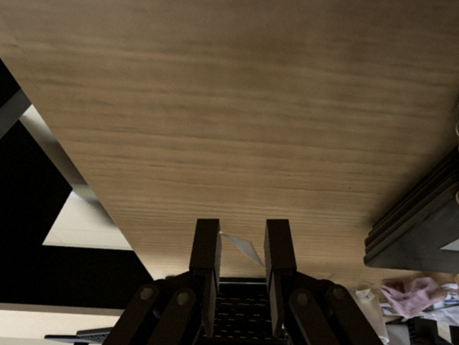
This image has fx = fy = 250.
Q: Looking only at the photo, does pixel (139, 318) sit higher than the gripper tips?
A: No.
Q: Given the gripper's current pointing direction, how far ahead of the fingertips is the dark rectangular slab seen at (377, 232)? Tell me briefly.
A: Approx. 5.5 cm.
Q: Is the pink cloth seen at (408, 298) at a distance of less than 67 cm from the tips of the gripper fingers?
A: yes
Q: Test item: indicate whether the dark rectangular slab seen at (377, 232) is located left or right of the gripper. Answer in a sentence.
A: The answer is right.
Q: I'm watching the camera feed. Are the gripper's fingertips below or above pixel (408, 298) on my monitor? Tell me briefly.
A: The gripper's fingertips appear above pixel (408, 298) in the photo.
